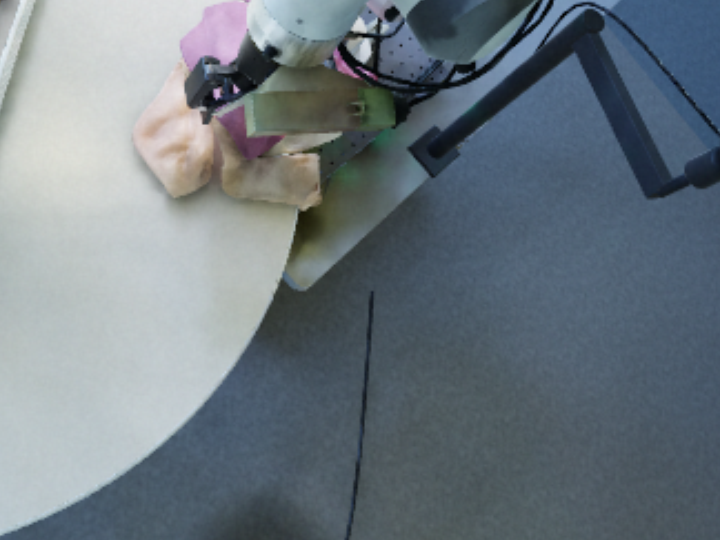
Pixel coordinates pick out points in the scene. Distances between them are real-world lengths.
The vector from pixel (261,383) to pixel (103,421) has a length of 1.22 metres.
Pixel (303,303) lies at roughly 2.14 metres from the camera.
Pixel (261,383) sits 2.03 metres from the camera.
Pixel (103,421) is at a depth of 0.81 metres.
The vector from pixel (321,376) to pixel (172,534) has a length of 0.52 metres.
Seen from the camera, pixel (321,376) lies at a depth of 2.10 metres.
